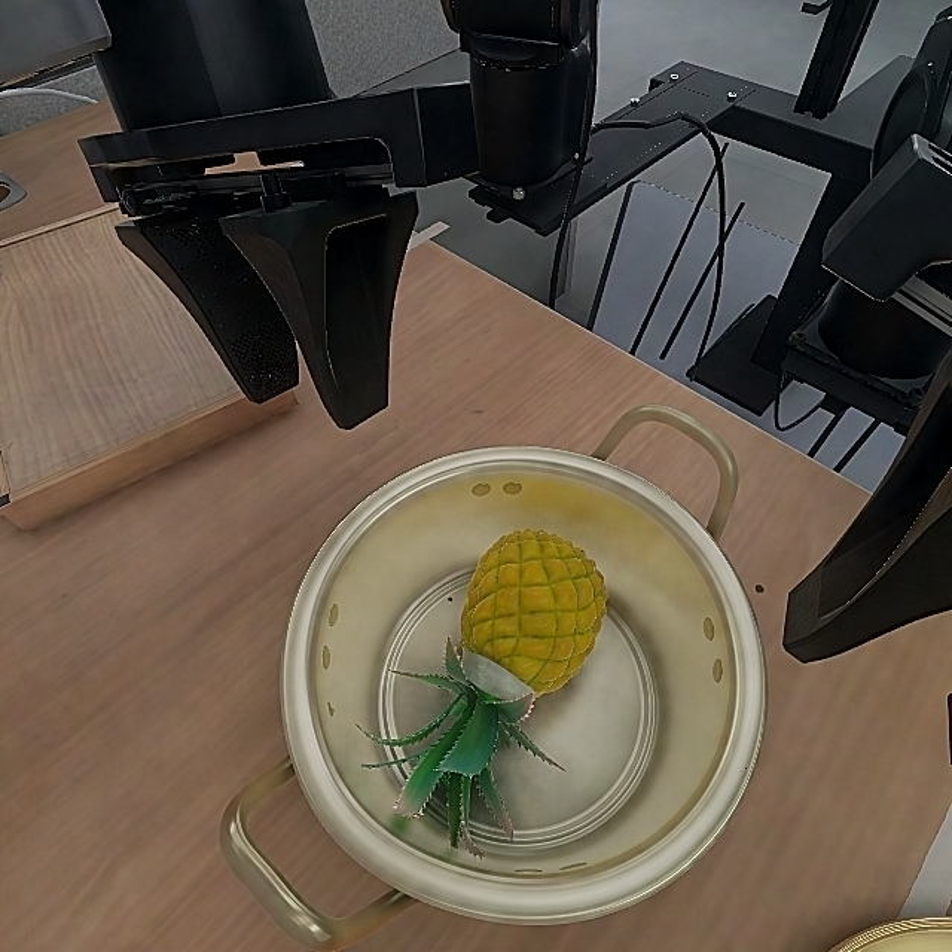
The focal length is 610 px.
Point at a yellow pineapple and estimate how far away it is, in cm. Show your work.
Pixel: (500, 676)
Edges: (404, 816), (596, 565)
Size in the image = √((596 - 404)² + (816 - 565)²) = 316 px
Physical size ≈ 11.4 cm
Distance from the camera = focal length · physical size / size in the image = 610 · 11.4 / 316 = 22.0 cm
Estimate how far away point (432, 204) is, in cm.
107.5
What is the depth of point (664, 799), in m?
0.21
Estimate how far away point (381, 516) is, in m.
0.25
